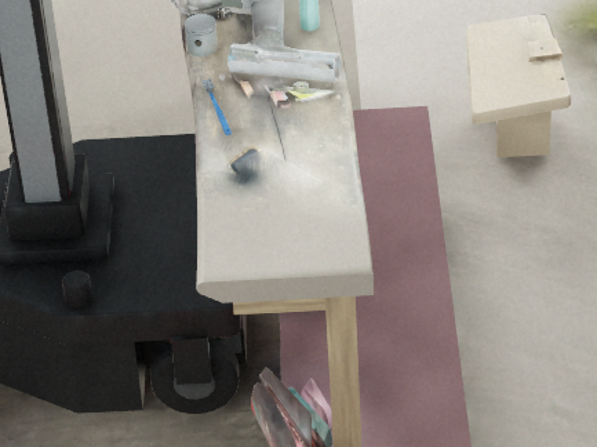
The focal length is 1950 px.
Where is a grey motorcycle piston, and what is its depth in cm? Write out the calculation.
Pixel: (203, 28)
Endpoints: (199, 13), (203, 56)
Size in the image = √((203 − 199)² + (56 − 13)²) = 43 px
Actual size ≈ 7.9 cm
Depth = focal length × actual size / size in the image = 1950 × 7.9 / 43 = 358.3 cm
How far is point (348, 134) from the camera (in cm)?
340.5
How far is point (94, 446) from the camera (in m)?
3.801
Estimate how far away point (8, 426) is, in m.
3.861
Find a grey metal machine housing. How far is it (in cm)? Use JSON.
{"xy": [268, 25], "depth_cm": 361.1}
